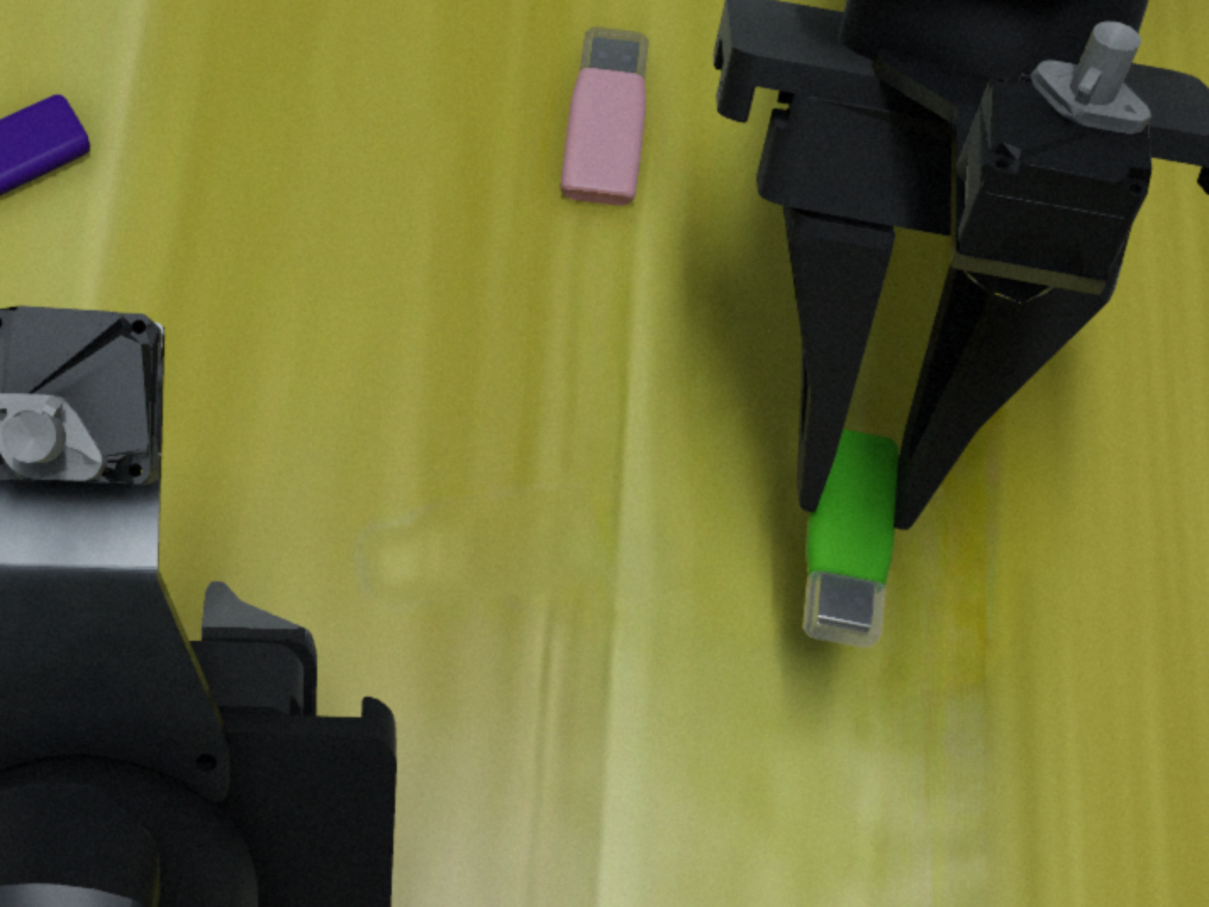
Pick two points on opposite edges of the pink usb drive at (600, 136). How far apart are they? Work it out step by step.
Physical span ≈ 2.1 cm
Edge pixels: (566, 132), (642, 141)
Span in pixels = √((642 - 566)² + (141 - 132)²) = 77 px
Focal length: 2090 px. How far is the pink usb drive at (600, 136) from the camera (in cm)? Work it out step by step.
Distance = focal length × physical span / span in pixels = 2090 × 2.1 / 77 = 57.0 cm
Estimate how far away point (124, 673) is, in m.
0.331
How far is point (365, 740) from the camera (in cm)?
34.0
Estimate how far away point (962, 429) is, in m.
0.437
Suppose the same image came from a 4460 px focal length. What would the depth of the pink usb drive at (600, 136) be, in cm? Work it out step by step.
Distance = focal length × physical span / span in pixels = 4460 × 2.1 / 77 = 121.6 cm
